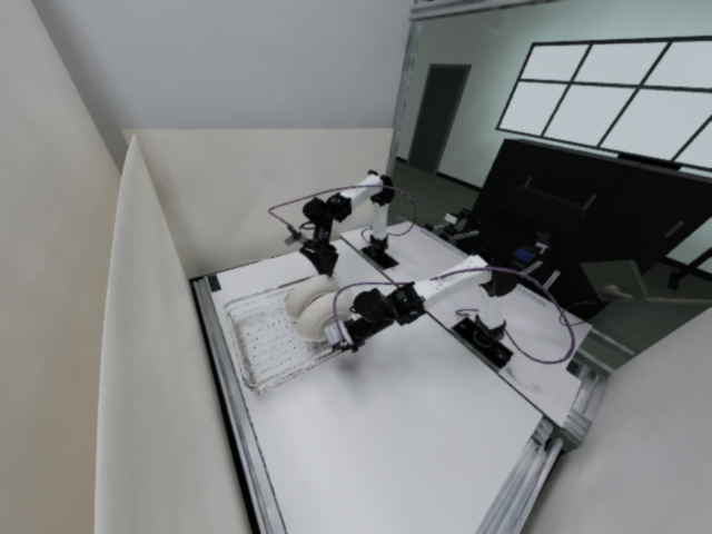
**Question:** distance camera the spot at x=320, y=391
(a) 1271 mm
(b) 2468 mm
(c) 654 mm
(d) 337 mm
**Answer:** (c)

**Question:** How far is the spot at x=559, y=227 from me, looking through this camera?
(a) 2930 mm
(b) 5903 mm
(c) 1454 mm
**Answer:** (c)

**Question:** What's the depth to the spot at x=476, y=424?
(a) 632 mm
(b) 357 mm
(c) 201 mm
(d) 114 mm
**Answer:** (a)

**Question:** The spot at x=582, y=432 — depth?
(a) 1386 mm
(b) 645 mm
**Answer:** (b)

